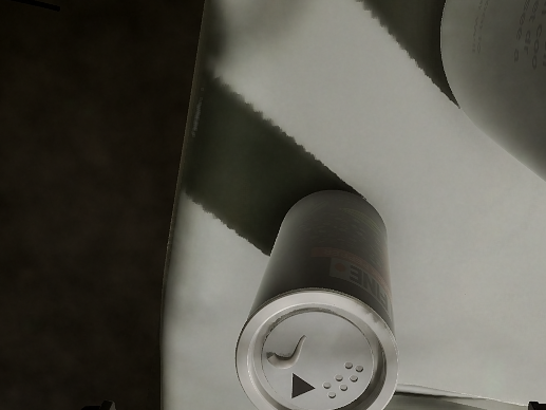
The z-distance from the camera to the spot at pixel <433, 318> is 26.3 centimeters.
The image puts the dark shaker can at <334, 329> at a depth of 16.8 centimeters.
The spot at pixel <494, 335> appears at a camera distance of 26.3 centimeters.
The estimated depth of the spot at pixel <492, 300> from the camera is 25.9 centimeters.
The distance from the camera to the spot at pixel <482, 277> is 25.6 centimeters.
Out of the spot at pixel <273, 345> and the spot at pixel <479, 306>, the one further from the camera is the spot at pixel <479, 306>.
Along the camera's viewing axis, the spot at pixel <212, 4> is 23.7 centimeters out.
